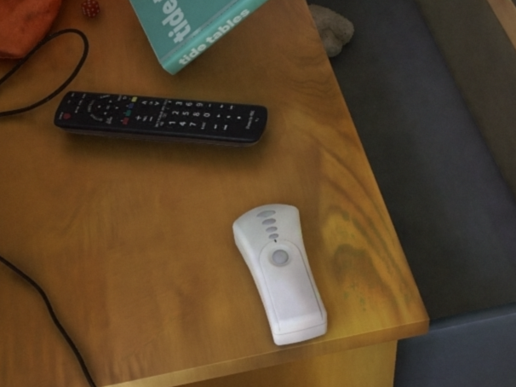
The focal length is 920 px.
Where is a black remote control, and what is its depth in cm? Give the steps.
Pixel: (85, 106)
Endpoints: (56, 111), (266, 127)
Size in the image = sqrt((266 - 56)^2 + (127 - 111)^2) = 211 px
Real size ≈ 21.4 cm
Depth = focal length * real size / size in the image = 920 * 21.4 / 211 = 93.3 cm
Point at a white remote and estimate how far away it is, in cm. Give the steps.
Pixel: (282, 300)
Endpoints: (254, 281), (309, 265)
Size in the image = sqrt((309 - 254)^2 + (281 - 265)^2) = 57 px
Real size ≈ 4.9 cm
Depth = focal length * real size / size in the image = 920 * 4.9 / 57 = 79.1 cm
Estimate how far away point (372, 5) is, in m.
1.38
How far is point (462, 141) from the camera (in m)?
1.19
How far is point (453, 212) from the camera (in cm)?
112.4
